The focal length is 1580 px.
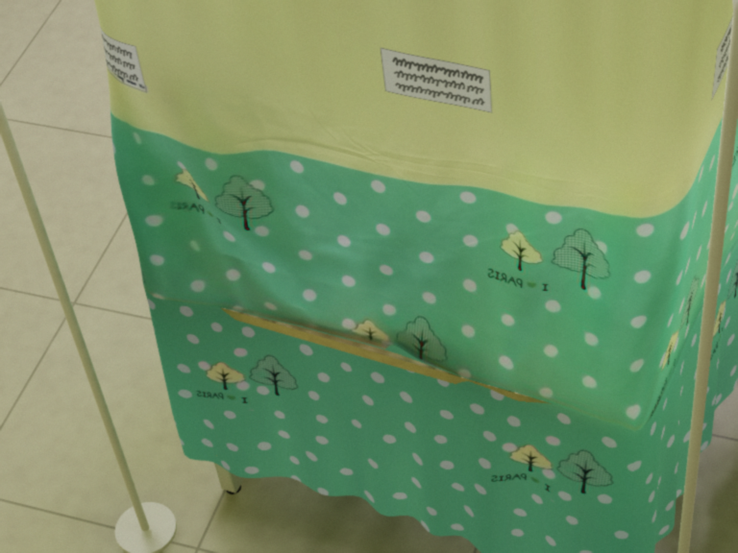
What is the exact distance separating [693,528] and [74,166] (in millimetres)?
2005

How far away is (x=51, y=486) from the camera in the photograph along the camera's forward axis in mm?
3691

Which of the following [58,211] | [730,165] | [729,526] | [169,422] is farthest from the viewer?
[58,211]

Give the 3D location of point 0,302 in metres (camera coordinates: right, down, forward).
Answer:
(-0.956, 0.069, 4.098)

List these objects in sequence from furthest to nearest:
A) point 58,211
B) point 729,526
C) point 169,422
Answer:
1. point 58,211
2. point 169,422
3. point 729,526

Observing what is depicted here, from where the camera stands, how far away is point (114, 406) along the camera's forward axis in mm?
3834

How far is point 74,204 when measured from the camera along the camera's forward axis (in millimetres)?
4318

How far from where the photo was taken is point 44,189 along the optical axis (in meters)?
4.37

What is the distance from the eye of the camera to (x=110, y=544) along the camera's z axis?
356.8cm

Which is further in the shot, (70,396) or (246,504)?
(70,396)

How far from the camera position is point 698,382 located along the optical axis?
7.897ft

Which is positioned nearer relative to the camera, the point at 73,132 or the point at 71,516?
the point at 71,516

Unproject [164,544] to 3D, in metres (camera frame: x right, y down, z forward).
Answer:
(-0.458, 0.602, 3.540)

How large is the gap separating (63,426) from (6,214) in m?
0.78

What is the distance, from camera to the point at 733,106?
1.99 meters

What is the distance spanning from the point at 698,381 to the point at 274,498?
1.45 metres

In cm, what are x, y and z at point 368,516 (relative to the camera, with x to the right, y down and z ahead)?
(-0.1, 54.0, 355.7)

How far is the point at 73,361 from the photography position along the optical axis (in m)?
3.94

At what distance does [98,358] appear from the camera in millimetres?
3941

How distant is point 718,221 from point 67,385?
84.97 inches

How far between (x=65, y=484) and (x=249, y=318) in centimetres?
92.9

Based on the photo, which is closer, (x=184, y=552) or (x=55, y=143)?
(x=184, y=552)

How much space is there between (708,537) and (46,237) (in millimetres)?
1580
